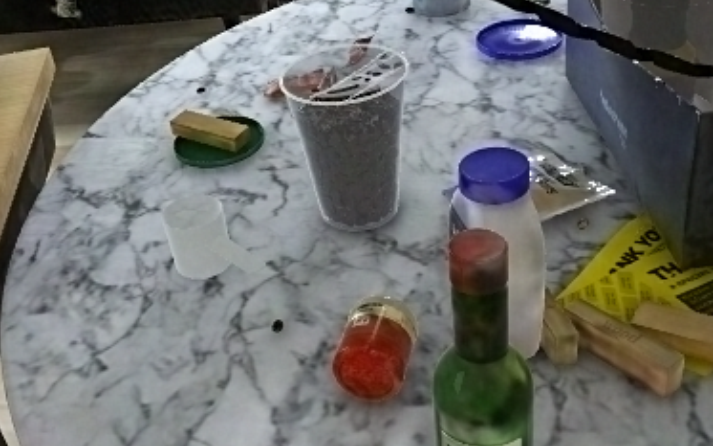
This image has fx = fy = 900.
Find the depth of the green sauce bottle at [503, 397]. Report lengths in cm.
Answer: 41.4
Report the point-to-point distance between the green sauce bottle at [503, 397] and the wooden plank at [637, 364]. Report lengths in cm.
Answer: 16.4
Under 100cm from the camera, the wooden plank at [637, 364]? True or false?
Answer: true
